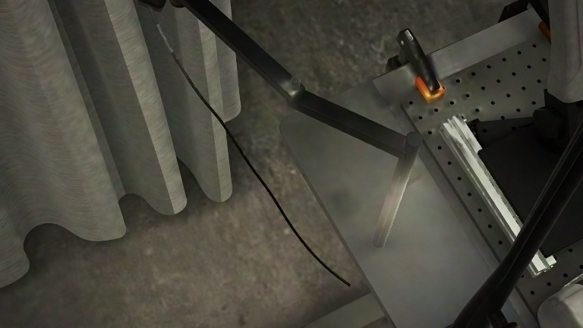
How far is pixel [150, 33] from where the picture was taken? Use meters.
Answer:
About 2.0 m
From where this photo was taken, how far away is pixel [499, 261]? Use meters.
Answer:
About 1.4 m
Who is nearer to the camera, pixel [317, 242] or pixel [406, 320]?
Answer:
Pixel [406, 320]
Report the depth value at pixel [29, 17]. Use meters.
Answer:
About 1.6 m
